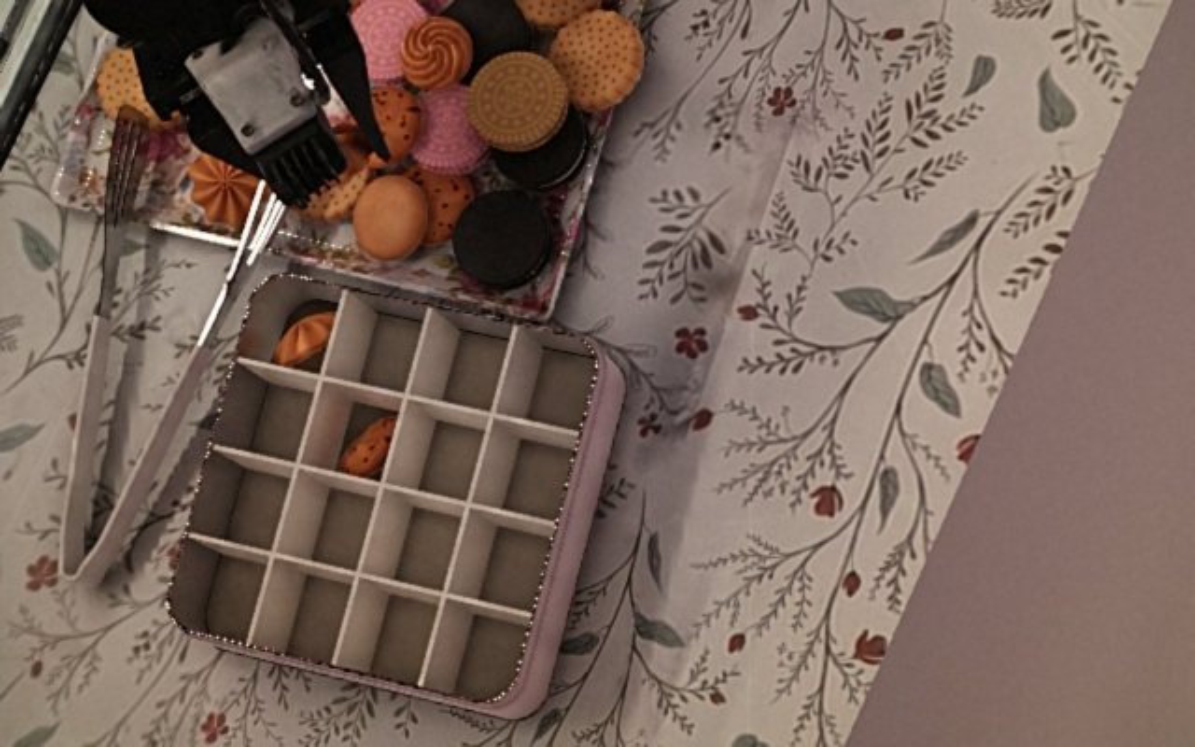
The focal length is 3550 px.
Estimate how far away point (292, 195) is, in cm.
155.1
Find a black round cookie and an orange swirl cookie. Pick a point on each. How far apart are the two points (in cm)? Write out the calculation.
Black round cookie: at (520, 245), depth ≈ 174.7 cm
Orange swirl cookie: at (441, 53), depth ≈ 176.9 cm
Gap in the image plane ≈ 10.4 cm
Depth gap = 176.9 − 174.7 = 2.2 cm
Straight-line distance = √(gap in the image plane² + depth gap²) = √(10.4² + 2.2²) = 10.6 cm
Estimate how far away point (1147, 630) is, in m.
1.007
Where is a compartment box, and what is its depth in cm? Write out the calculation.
Pixel: (309, 583)
Edges: (209, 443), (587, 541)
Apparent size = √((587 − 209)² + (541 − 443)²) = 390 px
Physical size ≈ 19.5 cm
Distance from the camera = focal length × physical size / apparent size = 3550 × 19.5 / 390 = 177.5 cm
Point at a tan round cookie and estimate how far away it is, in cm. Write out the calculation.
Pixel: (387, 234)
Edges: (390, 175), (390, 260)
Apparent size = 260 − 175 = 85 px
Physical size ≈ 4.3 cm
Distance from the camera = focal length × physical size / apparent size = 3550 × 4.3 / 85 = 179.6 cm
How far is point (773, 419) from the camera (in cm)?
171.5
